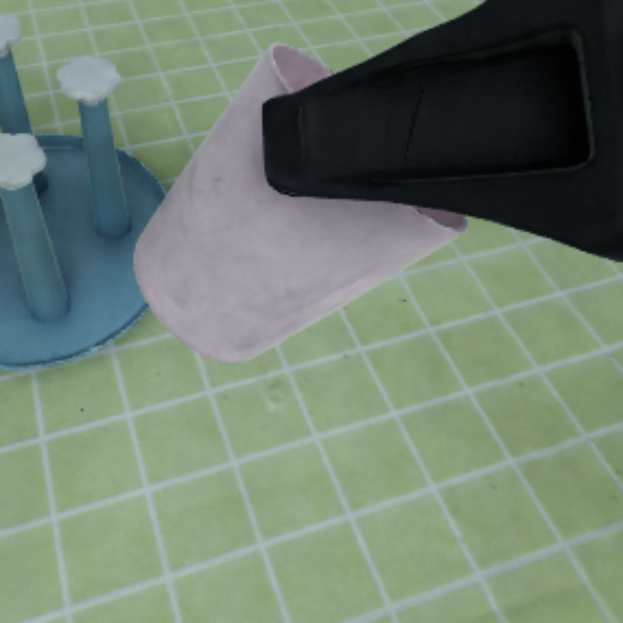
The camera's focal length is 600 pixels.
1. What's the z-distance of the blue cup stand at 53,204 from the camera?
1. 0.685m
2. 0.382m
2. 0.382m
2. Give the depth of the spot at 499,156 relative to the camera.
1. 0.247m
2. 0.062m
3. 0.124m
3. 0.124m
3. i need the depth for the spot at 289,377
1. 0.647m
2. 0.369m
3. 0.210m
2. 0.369m
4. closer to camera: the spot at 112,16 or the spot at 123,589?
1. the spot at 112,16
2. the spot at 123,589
2. the spot at 123,589
